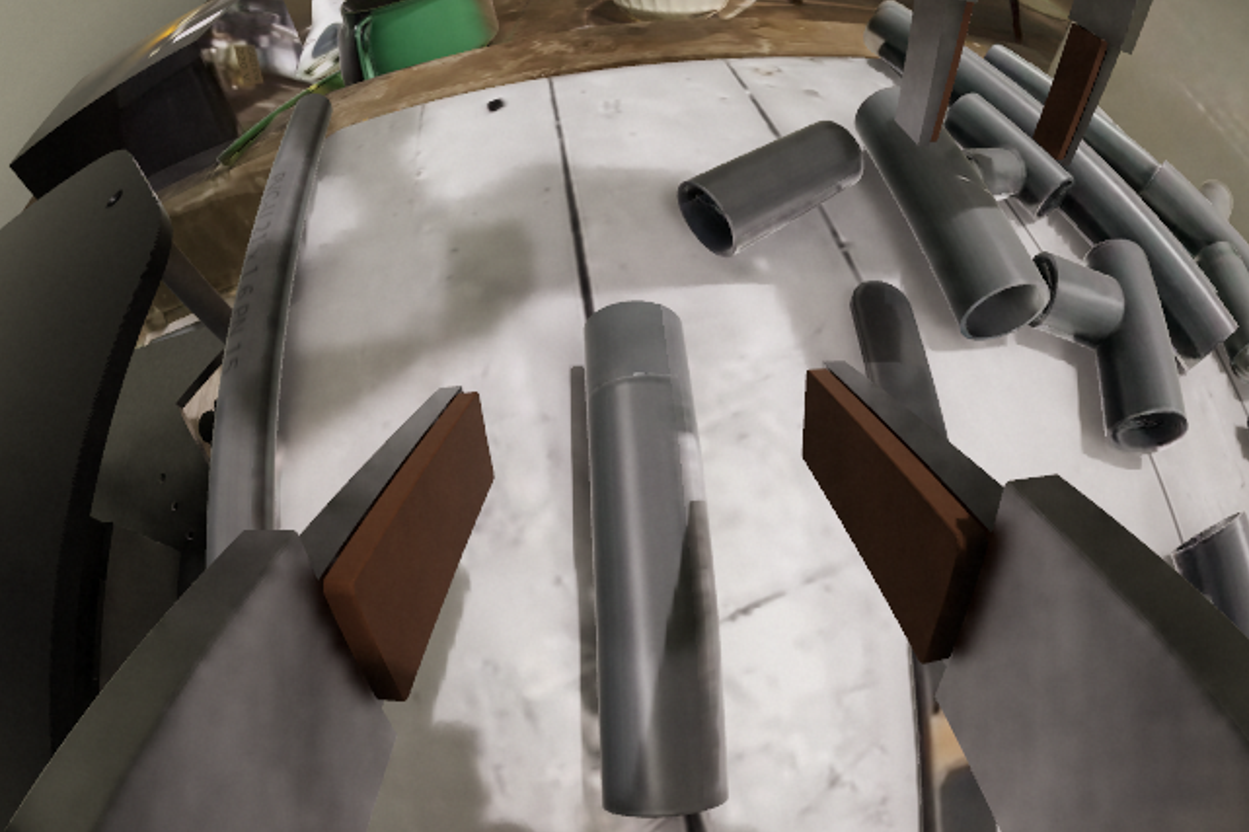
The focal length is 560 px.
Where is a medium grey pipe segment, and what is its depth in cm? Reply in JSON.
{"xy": [663, 704], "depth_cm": 9.8}
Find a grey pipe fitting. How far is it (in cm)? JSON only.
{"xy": [1140, 351], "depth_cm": 13.2}
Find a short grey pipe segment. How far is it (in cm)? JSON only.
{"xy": [831, 162], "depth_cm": 16.7}
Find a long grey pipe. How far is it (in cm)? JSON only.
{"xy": [238, 497], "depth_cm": 12.3}
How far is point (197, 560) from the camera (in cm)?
28.2
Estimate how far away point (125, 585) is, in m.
0.224
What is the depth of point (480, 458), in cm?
8.0
